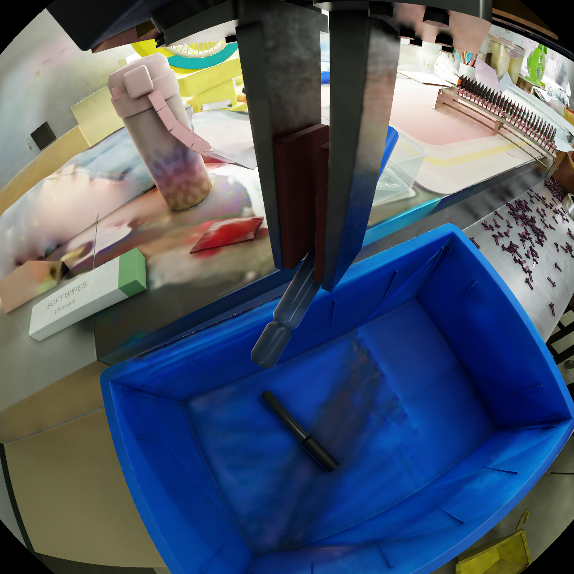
Operator: Depth-wise, which is further back, the green white small carton seen at column 62, row 306 or the metal rack seen at column 444, row 100?
Robot: The metal rack
Operator: Depth-wise, which is further back, the spot at pixel column 443, row 131 or the spot at pixel column 259, row 312?
Robot: The spot at pixel column 443, row 131
Operator: Depth-wise, which is further back, the spot at pixel column 172, row 346 or the spot at pixel column 150, row 298?
Robot: The spot at pixel column 150, row 298
